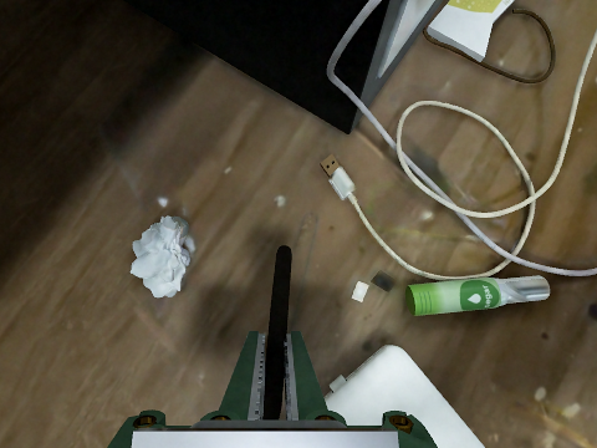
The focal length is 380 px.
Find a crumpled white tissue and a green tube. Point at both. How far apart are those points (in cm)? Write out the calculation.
Crumpled white tissue: at (167, 240), depth ≈ 24.3 cm
Green tube: at (417, 299), depth ≈ 23.1 cm
Gap in the image plane ≈ 15.9 cm
Depth gap = 24.3 - 23.1 = 1.2 cm
Total distance = sqrt(gap in the image plane^2 + depth gap^2) = sqrt(15.9^2 + 1.2^2) = 15.9 cm
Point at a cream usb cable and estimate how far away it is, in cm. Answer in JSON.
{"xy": [469, 213], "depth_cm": 22.6}
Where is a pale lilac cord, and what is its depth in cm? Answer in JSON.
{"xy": [464, 218], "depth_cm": 24.4}
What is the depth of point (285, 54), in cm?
23.7
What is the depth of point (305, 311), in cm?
25.1
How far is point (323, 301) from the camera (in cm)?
25.2
